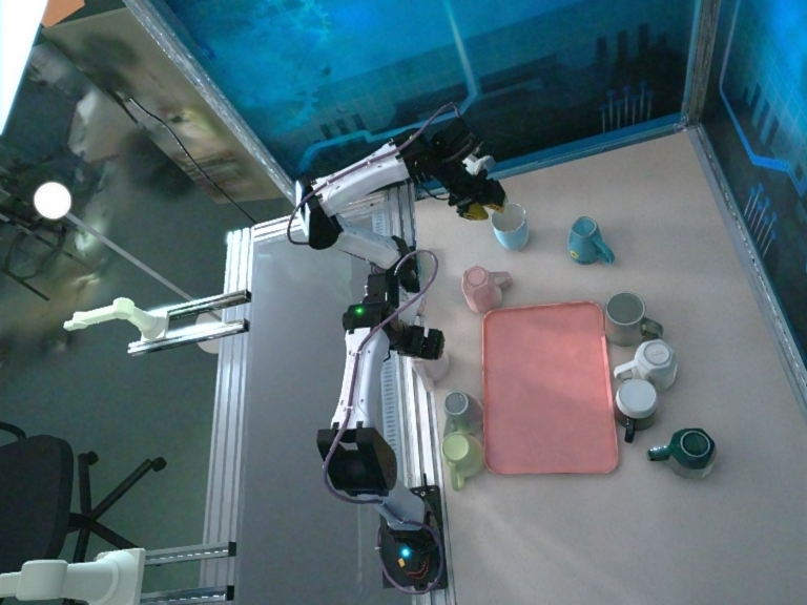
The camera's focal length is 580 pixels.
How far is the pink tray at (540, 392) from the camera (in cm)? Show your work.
Physical span ≈ 37.9 cm
Edge pixels: (543, 304), (552, 474)
Span in pixels = √((552 - 543)² + (474 - 304)²) = 170 px
Depth = focal length × physical span / span in pixels = 580 × 37.9 / 170 = 129.3 cm
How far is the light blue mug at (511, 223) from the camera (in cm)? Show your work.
Physical span ≈ 9.1 cm
Edge pixels: (498, 239), (525, 210)
Span in pixels = √((525 - 498)² + (239 - 210)²) = 40 px
Depth = focal length × physical span / span in pixels = 580 × 9.1 / 40 = 131.9 cm
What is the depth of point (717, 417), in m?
1.126
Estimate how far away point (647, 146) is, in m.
1.434
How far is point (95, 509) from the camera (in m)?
2.249
